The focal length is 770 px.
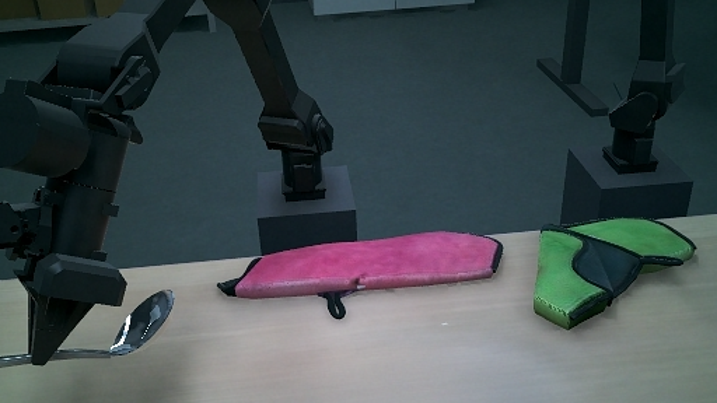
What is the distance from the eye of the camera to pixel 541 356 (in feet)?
2.658

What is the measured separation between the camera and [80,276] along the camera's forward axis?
57.2cm

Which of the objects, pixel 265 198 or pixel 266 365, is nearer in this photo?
pixel 266 365

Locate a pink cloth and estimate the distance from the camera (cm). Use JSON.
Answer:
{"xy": [465, 260], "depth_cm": 93.7}

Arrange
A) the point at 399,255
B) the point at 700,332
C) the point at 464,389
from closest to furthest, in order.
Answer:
the point at 464,389 → the point at 700,332 → the point at 399,255

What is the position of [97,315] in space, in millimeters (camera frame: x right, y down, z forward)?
(-304, 133, 896)

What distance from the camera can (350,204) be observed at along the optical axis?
1.104m

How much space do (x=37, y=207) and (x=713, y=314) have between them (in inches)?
27.94

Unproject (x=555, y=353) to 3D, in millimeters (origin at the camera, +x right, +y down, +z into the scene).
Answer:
(208, 161, 813)

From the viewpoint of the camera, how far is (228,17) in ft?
2.893

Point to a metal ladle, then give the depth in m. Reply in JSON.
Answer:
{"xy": [156, 322], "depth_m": 0.714}

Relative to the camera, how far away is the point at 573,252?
0.921 m

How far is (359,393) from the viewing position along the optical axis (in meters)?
0.771

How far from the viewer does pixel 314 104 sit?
1047mm

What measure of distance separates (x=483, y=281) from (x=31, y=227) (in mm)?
526

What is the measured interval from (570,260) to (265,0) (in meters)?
0.461

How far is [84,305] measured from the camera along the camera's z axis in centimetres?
64.3

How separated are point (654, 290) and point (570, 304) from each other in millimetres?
133

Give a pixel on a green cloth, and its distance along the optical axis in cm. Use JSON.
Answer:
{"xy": [584, 249], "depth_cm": 93.1}

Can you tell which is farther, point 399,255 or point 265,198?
point 265,198
